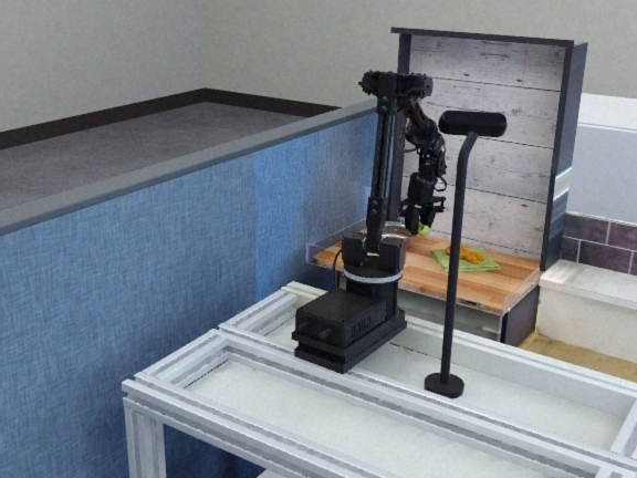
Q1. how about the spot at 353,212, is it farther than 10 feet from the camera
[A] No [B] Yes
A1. A

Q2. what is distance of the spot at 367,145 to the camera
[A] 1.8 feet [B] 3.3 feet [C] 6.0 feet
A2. C

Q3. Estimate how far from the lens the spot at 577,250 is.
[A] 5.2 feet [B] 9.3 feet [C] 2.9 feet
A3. A

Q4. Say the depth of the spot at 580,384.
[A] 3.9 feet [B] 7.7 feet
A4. A

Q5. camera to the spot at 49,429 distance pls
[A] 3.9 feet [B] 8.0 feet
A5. A

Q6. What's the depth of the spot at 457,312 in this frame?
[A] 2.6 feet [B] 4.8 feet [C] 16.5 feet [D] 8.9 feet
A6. B

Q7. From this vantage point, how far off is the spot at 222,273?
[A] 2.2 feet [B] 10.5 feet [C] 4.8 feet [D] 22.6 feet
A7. C

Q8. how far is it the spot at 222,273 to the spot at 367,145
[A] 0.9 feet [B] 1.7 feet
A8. B

